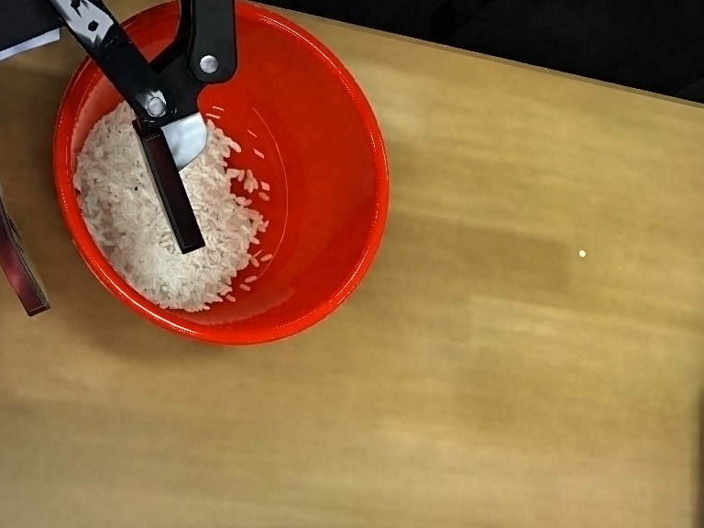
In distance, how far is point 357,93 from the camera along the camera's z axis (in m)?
0.52

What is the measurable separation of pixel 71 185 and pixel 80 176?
3.7cm

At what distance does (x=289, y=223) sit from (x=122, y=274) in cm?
6.2

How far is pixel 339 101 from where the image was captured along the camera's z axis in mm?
522

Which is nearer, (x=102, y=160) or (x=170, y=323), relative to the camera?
(x=170, y=323)

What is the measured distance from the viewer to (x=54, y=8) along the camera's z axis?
1.412 feet

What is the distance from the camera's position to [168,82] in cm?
45.3

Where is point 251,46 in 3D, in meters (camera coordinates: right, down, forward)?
(-0.032, -0.070, 0.522)

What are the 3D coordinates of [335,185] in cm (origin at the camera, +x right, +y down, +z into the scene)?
(-0.5, -2.6, 53.2)

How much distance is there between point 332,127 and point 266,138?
0.03 m

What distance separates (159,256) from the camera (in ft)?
1.70

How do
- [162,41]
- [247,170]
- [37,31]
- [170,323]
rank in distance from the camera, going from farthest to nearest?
[247,170]
[162,41]
[170,323]
[37,31]

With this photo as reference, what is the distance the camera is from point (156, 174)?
0.46 m

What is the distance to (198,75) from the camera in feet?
1.48

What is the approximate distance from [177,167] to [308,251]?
0.08m

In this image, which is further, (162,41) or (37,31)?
(162,41)

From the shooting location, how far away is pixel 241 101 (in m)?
0.54

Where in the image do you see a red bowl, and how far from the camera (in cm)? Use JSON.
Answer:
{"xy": [312, 201], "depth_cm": 53.9}
